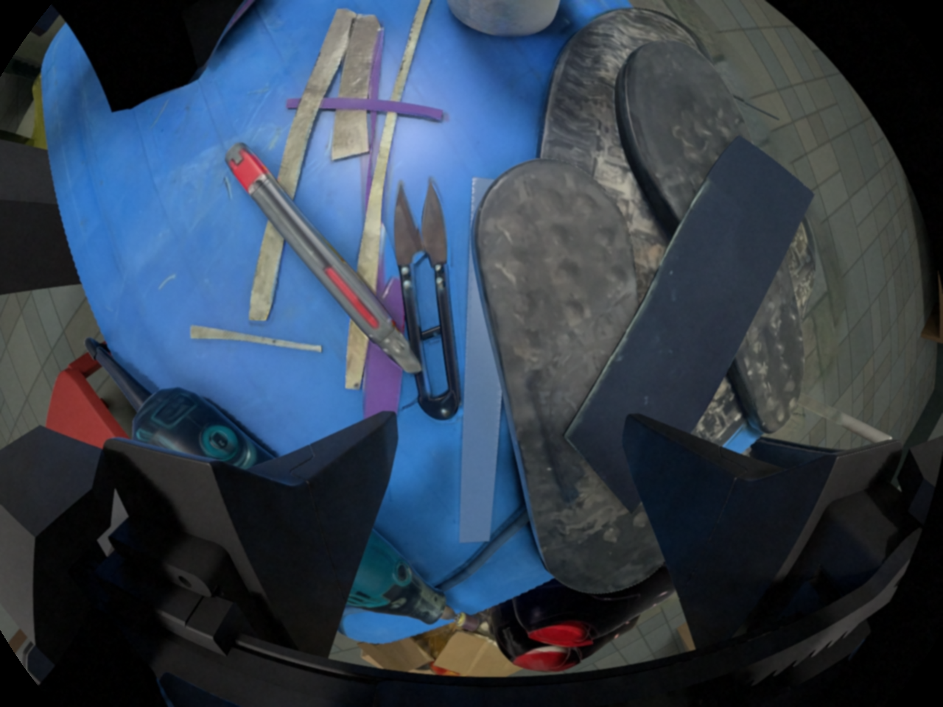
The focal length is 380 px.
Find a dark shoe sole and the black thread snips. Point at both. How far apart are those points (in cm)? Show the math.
Dark shoe sole: at (543, 330), depth: about 16.4 cm
Black thread snips: at (409, 252), depth: about 17.2 cm
Offset across the image: about 7.1 cm
Depth offset = 17.2 - 16.4 = 0.8 cm
Straight-line distance = sqrt(offset across the image^2 + depth offset^2) = sqrt(7.1^2 + 0.8^2) = 7.1 cm
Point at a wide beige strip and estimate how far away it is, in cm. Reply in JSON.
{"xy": [353, 57], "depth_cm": 14.7}
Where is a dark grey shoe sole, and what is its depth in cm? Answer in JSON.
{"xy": [685, 135], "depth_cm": 14.9}
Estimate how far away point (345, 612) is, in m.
0.212
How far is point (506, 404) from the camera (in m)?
0.180
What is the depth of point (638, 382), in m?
0.170
